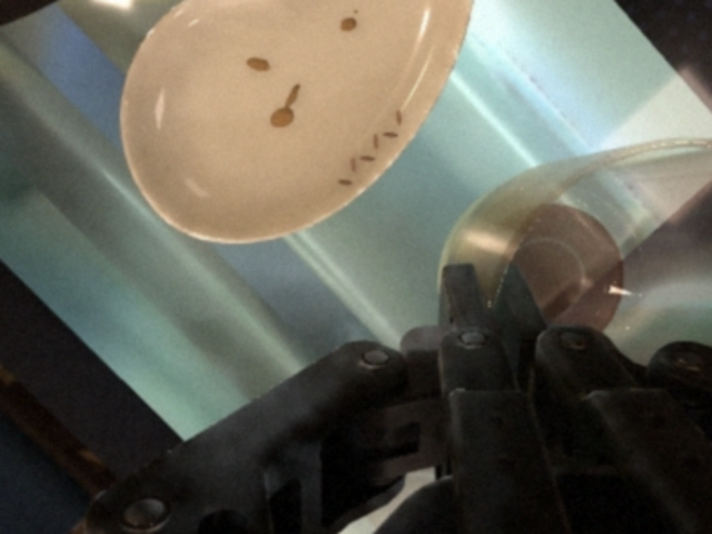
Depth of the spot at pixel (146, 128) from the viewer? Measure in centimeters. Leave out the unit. 34.1
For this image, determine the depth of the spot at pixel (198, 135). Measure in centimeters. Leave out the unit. 34.8
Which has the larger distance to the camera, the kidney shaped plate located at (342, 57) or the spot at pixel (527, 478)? kidney shaped plate located at (342, 57)
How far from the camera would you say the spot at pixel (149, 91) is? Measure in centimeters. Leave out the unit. 33.9
